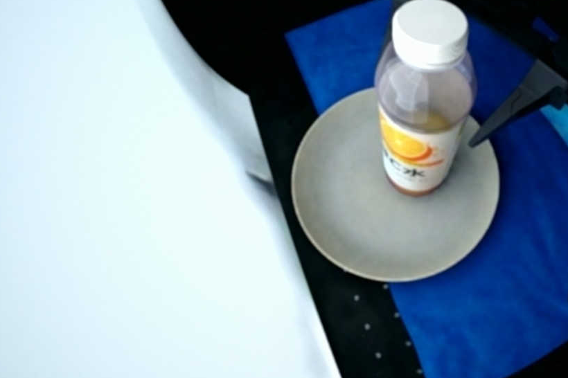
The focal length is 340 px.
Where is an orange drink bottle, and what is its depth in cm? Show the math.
Position in the image: (411, 160)
Opposite edges: (379, 115), (465, 125)
Apparent size = sqrt((465 - 379)**2 + (125 - 115)**2) = 87 px
Real size ~ 5.9 cm
Distance = focal length * real size / apparent size = 340 * 5.9 / 87 = 23.1 cm
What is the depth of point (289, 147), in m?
0.38
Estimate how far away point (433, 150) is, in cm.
22.3
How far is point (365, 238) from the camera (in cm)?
32.0
